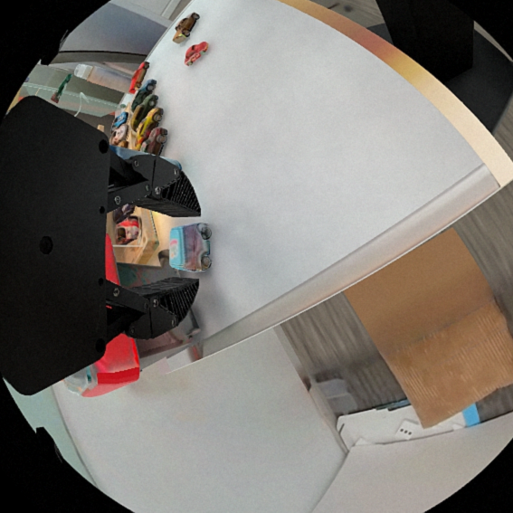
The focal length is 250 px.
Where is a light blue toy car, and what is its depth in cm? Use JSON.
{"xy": [182, 243], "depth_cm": 18.4}
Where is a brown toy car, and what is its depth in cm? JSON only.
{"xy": [183, 32], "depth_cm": 24.9}
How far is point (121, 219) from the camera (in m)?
0.28
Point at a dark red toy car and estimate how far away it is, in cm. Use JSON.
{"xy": [147, 147], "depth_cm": 24.8}
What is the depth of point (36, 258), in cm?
4.1
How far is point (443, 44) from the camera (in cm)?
30.4
